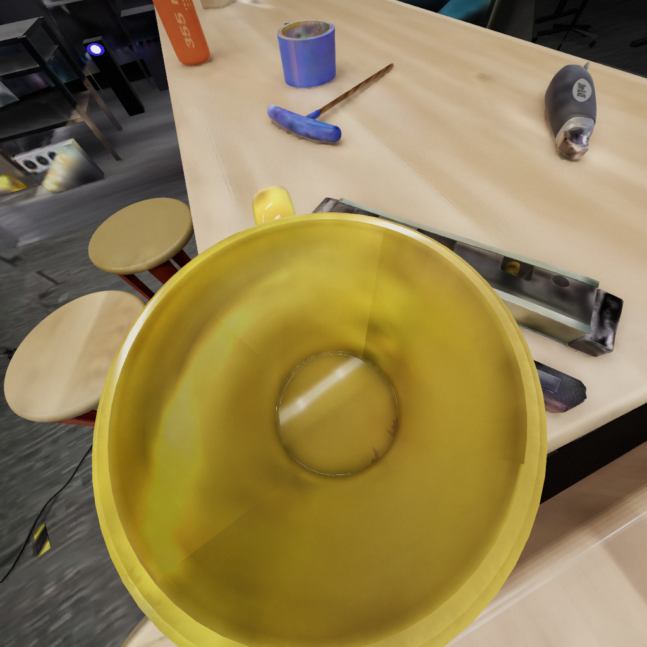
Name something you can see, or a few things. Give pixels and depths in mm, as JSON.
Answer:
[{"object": "yellow mug", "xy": [348, 391], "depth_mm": 138}]

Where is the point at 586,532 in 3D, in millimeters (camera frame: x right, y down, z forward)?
(123, 98, 106)

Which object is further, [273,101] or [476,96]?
[273,101]

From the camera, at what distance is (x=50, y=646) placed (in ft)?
2.578

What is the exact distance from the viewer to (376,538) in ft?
0.166

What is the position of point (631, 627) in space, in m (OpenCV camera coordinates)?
(0.124, 0.122, 0.091)

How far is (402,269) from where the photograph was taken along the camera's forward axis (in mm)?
68

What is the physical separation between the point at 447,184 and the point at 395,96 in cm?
21.2

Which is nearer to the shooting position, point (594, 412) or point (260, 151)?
point (594, 412)

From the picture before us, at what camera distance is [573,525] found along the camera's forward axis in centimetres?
11.2

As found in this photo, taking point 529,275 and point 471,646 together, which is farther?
point 529,275

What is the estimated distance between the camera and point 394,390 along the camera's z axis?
0.134 m

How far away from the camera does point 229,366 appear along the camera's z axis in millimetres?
88

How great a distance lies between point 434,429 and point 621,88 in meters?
0.517

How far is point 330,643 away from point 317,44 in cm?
53.0

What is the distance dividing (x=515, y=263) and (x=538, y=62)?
0.436 metres

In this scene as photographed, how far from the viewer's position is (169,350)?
0.061 meters

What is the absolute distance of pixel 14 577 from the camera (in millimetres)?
877
